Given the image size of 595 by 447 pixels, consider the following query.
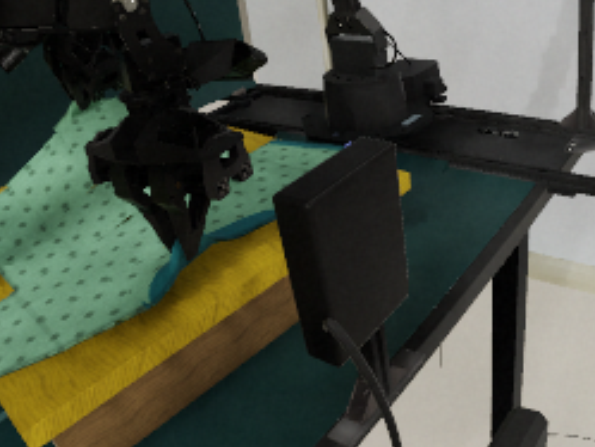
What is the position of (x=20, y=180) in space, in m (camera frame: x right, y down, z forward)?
(-0.344, -0.048, 0.684)

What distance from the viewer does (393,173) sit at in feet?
1.307

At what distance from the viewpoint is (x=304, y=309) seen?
39.0cm

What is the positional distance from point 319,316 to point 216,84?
3.117 feet

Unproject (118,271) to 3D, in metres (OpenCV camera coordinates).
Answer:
(-0.171, 0.046, 0.552)

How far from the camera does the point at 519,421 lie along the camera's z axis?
0.148 m

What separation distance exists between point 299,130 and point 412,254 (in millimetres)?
417

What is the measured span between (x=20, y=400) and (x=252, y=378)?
21.3 cm

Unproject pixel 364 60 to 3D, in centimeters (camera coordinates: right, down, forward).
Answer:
(9.8, -24.7, 88.3)

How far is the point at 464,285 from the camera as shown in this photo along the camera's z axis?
23.87 inches

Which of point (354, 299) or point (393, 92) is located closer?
point (354, 299)

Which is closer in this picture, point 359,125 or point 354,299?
point 354,299

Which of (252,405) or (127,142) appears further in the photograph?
(252,405)

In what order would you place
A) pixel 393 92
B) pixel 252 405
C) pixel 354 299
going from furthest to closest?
pixel 393 92 > pixel 252 405 > pixel 354 299

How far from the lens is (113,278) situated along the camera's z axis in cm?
53.5

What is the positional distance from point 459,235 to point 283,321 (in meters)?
0.243

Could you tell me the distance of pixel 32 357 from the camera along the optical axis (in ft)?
1.503

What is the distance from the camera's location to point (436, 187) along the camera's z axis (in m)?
0.799

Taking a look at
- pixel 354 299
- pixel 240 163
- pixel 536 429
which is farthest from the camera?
pixel 240 163

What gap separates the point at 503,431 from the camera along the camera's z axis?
147 mm

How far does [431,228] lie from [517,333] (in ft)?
1.524

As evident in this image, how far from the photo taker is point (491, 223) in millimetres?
696

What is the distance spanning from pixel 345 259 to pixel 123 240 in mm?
306
